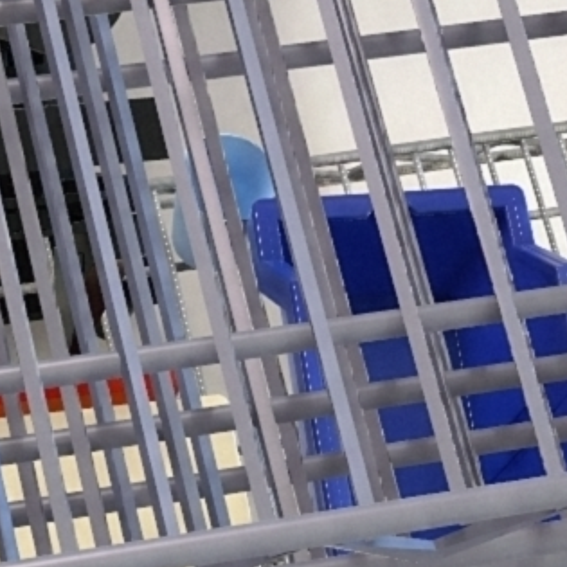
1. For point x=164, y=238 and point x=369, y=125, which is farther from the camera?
point x=164, y=238
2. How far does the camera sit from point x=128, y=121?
approximately 30.8 inches
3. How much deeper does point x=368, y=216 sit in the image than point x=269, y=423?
approximately 36.5 inches
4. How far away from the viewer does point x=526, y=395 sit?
approximately 26.9 inches
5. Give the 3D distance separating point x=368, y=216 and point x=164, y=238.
approximately 4.7 inches
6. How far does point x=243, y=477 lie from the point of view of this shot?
approximately 29.5 inches
